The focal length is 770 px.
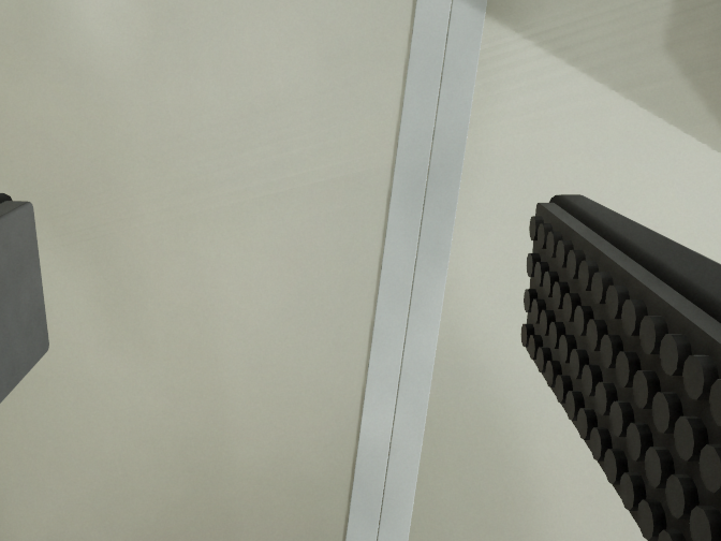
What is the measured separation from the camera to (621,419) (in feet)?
0.220

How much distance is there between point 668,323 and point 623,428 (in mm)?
12

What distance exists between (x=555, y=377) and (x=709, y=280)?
28 mm

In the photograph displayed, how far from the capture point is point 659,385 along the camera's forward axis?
2.43 inches

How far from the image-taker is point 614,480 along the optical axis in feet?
0.225

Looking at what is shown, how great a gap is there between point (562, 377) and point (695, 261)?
22mm

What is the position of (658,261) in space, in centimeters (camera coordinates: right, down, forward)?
(2.7, -0.1, 6.9)

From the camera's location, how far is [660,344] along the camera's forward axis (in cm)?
6.0

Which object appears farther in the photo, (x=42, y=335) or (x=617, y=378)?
(x=42, y=335)

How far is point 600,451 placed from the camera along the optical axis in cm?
7.2

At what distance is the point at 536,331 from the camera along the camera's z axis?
0.322ft

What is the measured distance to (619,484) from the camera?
0.227 feet

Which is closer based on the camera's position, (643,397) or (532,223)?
(643,397)

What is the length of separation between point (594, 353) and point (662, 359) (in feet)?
0.059

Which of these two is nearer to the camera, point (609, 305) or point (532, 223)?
point (609, 305)

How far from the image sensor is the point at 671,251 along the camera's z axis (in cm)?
7.2

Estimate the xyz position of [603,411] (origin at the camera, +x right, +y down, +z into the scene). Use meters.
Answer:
(0.023, 0.013, 0.071)

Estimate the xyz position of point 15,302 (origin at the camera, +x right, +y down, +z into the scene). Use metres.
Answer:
(-0.041, 0.004, 0.090)

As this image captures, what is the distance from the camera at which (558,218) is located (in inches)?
3.51
